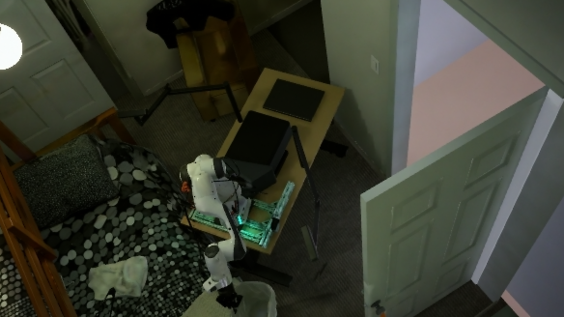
(1) Which one is closer to the lens, the dark speckled pillow near 69,174 or the white room door near 435,238, in this image?
Solution: the white room door
(2) Depth reading at the laptop near 285,96? Report lengths in feet. A rough figure will do.
Solution: 12 ft
(3) Along the viewing direction, how far away is the white bin near 262,306? Report lengths in feet. A rough figure will do.
Solution: 9 ft
(4) Distance from camera to the white cloth near 115,273: does it exceed 20 ft?
Solution: no
(5) between point 171,254 and point 305,269 which is further from camera
Solution: point 305,269
(6) Find the difference in distance from the camera, point 349,89 versus point 93,302. Report lengths in feet. A rough figure will do.
Solution: 2 ft
(7) For this image, determine the depth of point 407,275. Report lengths in feet. A rough figure will do.
Solution: 9 ft
(8) Please report how much more distance separates the camera from point 126,305 than from point 394,258. Report lengths in feet. A rough figure will do.
Solution: 2 ft
